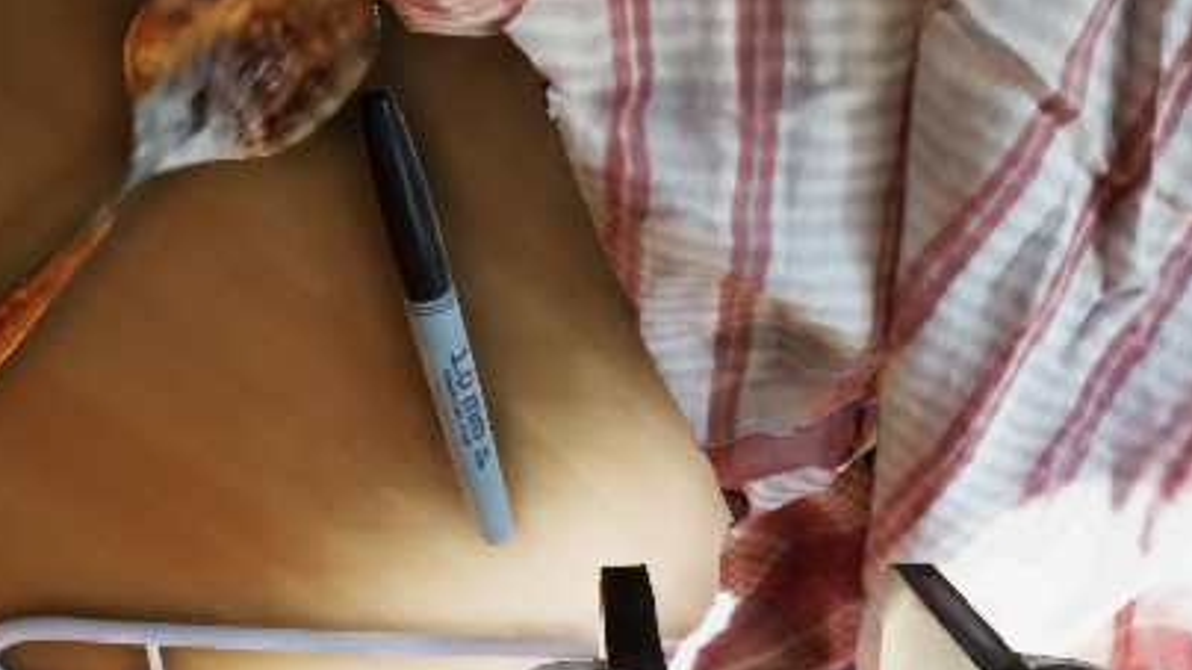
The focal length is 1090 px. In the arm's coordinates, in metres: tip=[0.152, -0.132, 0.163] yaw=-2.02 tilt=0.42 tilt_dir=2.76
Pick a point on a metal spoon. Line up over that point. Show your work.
Metal spoon: pixel (261, 45)
Where the gripper would land: (677, 284)
Gap right in the image ≈ -0.087 m
Gap up in the image ≈ 0.050 m
Image right, in the arm's axes = (cos(yaw), sin(yaw)) = (cos(-2.02), sin(-2.02)) = (-0.434, -0.901)
Image up, in the arm's axes = (-sin(yaw), cos(yaw)) = (0.901, -0.434)
Move = gap right · image right + gap up · image up = -0.087 · (-0.434, -0.901) + 0.050 · (0.901, -0.434) = (0.083, 0.057) m
New position = tip + move = (0.152, -0.132) + (0.083, 0.057) = (0.235, -0.075) m
Distance to move = √(0.083² + 0.057²) = 0.101 m
Lined up before moving (within 0.02 m)? 0.101 ≥ 0.02, so no
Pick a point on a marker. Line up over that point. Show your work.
Marker: pixel (485, 488)
Where the gripper would land: (677, 284)
Gap right in the image ≈ -0.047 m
Gap up in the image ≈ -0.067 m
Image right, in the arm's axes = (cos(yaw), sin(yaw)) = (cos(-2.02), sin(-2.02)) = (-0.434, -0.901)
Image up, in the arm's axes = (-sin(yaw), cos(yaw)) = (0.901, -0.434)
Move = gap right · image right + gap up · image up = -0.047 · (-0.434, -0.901) + (-0.067) · (0.901, -0.434) = (-0.040, 0.071) m
New position = tip + move = (0.152, -0.132) + (-0.040, 0.071) = (0.112, -0.061) m
Distance to move = √((-0.040)² + 0.071²) = 0.081 m
Lined up before moving (within 0.02 m)? 0.081 ≥ 0.02, so no
